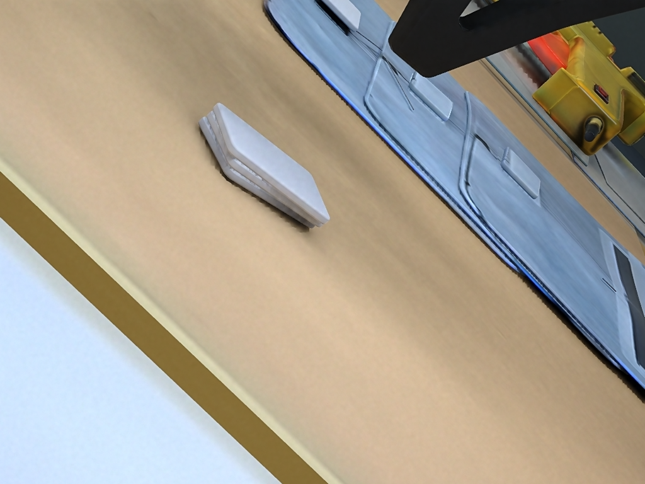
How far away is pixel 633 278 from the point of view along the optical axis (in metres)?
0.685

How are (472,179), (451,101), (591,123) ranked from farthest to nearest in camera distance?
(591,123) > (451,101) > (472,179)

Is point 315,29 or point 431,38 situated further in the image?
point 315,29

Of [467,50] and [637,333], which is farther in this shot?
[637,333]

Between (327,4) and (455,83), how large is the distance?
12.3 centimetres

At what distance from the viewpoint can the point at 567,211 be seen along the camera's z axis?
67.3 centimetres

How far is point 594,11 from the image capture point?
0.359m

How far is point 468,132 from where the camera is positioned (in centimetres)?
61.8

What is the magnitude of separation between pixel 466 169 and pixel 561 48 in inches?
15.68

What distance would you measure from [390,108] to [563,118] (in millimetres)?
337

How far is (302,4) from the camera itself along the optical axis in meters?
0.573

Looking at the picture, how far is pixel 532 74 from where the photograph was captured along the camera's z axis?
3.150 feet

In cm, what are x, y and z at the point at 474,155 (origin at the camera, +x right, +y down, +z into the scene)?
(5.6, -3.2, 59.6)

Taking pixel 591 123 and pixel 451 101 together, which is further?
pixel 591 123

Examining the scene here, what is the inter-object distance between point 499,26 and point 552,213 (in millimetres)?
272

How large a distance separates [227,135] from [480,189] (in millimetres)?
211

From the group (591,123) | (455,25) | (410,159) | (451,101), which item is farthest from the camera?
(591,123)

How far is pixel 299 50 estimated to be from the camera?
516mm

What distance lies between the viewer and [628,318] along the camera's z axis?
603 mm

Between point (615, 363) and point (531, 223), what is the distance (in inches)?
2.65

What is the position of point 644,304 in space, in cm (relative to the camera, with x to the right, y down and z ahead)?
(13.1, 2.5, 66.2)

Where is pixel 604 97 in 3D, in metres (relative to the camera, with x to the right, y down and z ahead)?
(0.153, -0.078, 0.881)

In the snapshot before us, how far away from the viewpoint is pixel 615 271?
663mm
